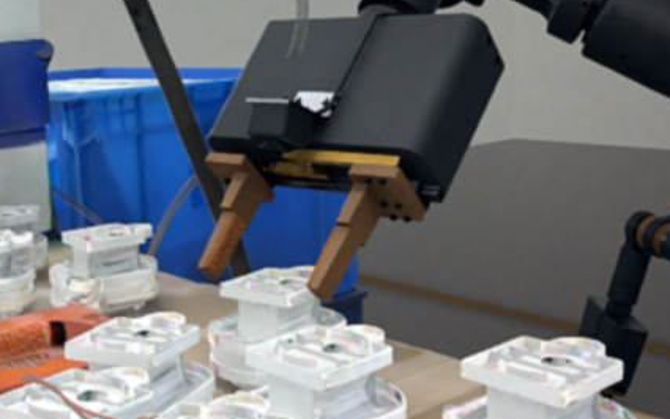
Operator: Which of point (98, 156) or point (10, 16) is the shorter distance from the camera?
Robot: point (10, 16)
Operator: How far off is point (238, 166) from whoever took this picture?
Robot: 51.1 centimetres
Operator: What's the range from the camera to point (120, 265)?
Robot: 61.3 centimetres
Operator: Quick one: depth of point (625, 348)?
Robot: 137.9 centimetres
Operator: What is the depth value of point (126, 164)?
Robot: 96.3 centimetres
